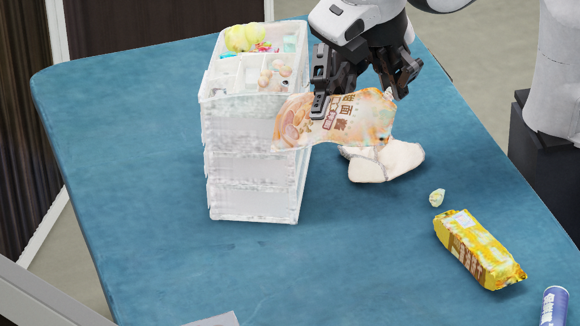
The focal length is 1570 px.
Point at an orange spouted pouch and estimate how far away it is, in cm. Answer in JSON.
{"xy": [376, 115], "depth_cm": 214.3}
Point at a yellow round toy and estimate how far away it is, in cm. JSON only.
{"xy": [255, 32], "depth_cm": 245.0}
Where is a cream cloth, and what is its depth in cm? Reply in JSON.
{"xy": [376, 170], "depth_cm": 250.0}
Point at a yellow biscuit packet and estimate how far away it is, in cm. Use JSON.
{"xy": [464, 231], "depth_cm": 237.4}
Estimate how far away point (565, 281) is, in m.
2.345
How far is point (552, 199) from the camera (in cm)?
268.6
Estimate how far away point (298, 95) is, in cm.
223.1
